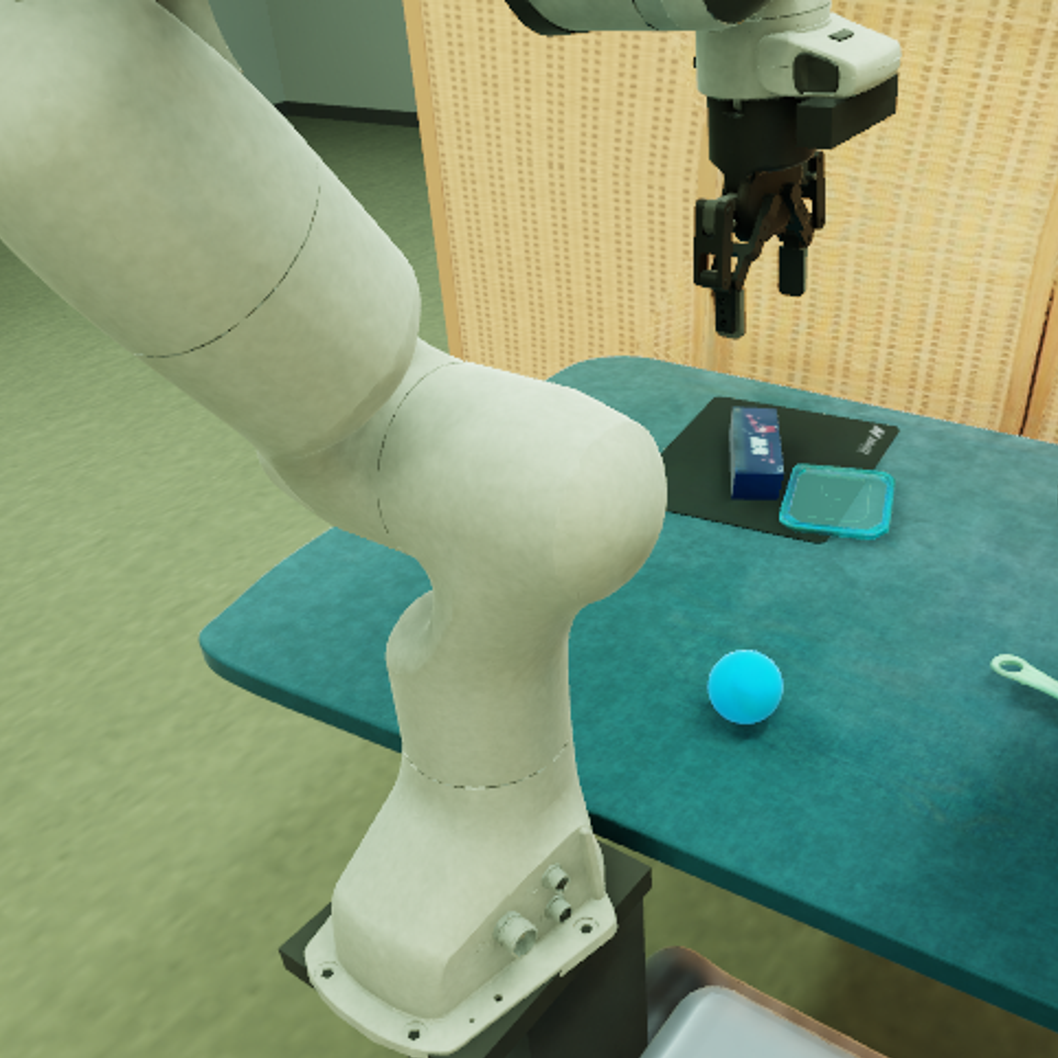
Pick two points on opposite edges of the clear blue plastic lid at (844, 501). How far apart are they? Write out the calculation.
Physical span ≈ 11.2 cm
Edges: (786, 495), (890, 507)
Span in pixels = √((890 - 786)² + (507 - 495)²) = 105 px
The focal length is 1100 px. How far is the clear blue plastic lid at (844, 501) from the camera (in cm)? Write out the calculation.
Distance from the camera = focal length · physical span / span in pixels = 1100 · 11.2 / 105 = 117.3 cm
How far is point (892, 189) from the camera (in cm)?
138.3
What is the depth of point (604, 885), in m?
0.779
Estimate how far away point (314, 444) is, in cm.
48.5
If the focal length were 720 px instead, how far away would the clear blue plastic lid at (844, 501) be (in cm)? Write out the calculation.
Distance from the camera = focal length · physical span / span in pixels = 720 · 11.2 / 105 = 76.8 cm
